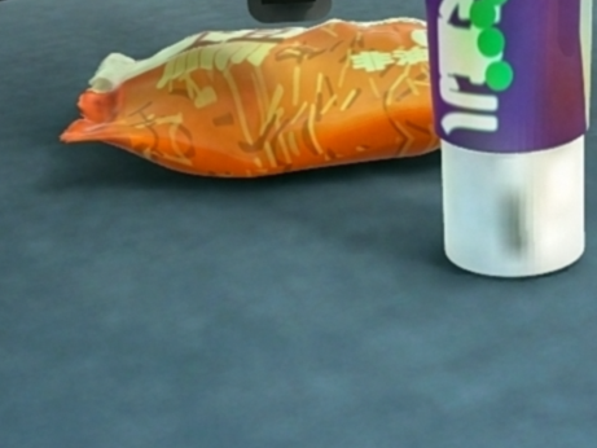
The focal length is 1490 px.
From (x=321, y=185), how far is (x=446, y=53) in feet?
0.275

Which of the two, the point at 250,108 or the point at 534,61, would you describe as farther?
the point at 250,108

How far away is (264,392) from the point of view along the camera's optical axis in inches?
11.68

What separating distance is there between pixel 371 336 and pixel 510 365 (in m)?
0.033

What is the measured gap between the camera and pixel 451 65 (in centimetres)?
32.4

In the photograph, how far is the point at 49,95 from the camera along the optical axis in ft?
1.609

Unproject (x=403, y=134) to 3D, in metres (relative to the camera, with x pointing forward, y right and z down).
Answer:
(0.392, 0.028, -0.024)

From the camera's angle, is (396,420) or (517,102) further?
(517,102)

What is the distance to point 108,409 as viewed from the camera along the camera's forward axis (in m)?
0.295

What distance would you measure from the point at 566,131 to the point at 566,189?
1.4 cm

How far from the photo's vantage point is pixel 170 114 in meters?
0.405

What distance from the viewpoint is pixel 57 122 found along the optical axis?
464 millimetres

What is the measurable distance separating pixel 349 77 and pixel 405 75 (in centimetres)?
1.6

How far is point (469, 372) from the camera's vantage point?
298mm

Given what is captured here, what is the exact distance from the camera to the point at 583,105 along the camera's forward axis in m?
0.329

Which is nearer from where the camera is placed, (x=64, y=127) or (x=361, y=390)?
(x=361, y=390)

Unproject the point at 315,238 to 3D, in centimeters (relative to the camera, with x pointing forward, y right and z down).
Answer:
(36.6, 0.4, 0.4)
